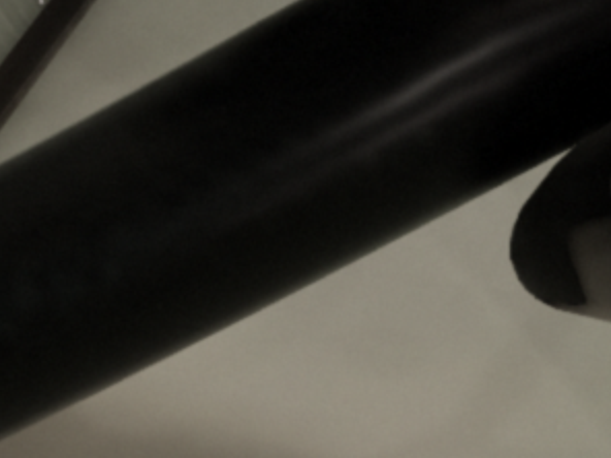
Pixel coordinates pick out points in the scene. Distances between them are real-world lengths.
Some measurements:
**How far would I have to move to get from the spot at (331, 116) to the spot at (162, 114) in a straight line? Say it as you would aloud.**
Fourteen millimetres

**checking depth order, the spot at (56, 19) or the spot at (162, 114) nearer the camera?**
The spot at (162, 114)

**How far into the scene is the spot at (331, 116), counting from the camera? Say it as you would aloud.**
Eighty-two millimetres

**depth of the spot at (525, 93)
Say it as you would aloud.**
Eighty-two millimetres

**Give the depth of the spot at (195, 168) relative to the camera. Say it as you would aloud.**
Eighty-three millimetres

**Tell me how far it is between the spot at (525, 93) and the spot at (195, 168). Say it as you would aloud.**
Twenty-five millimetres

